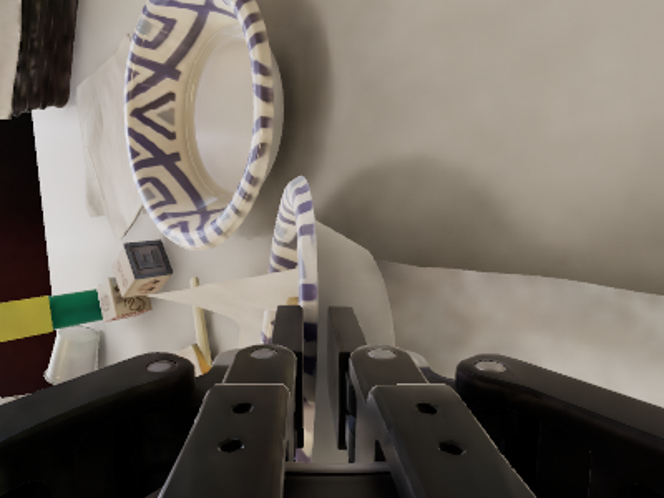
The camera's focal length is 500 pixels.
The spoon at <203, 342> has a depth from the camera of 332 millimetres.
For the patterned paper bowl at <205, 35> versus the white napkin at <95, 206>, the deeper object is the white napkin.
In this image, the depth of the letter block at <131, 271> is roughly 346 millimetres.
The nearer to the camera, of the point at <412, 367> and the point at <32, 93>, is the point at <412, 367>.
